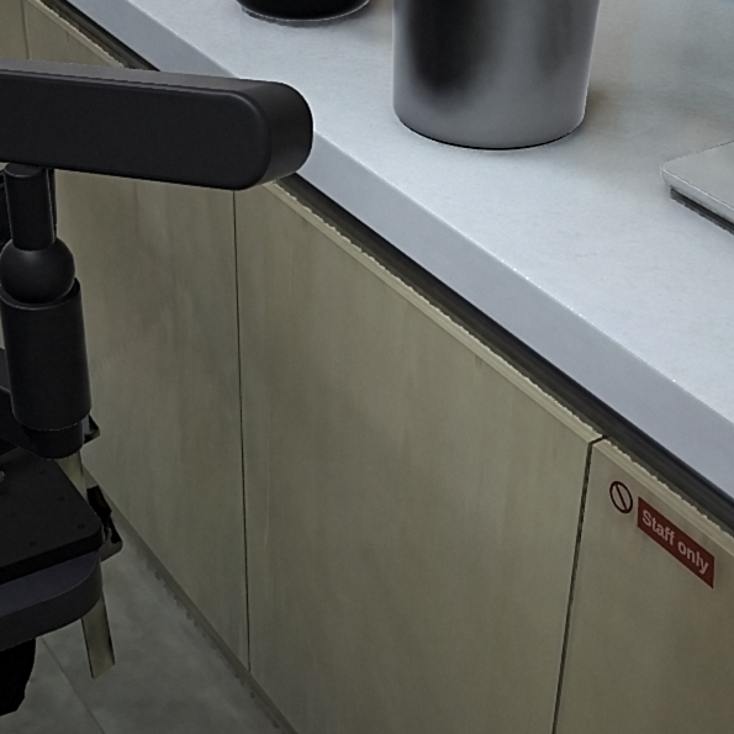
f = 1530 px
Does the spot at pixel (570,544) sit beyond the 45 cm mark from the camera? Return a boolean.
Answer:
true
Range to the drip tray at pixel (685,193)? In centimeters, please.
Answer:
104.0 cm
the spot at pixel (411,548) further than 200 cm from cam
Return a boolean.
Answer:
false
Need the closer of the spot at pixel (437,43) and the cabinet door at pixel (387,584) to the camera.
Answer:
the spot at pixel (437,43)
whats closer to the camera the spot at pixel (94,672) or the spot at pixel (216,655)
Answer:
the spot at pixel (94,672)
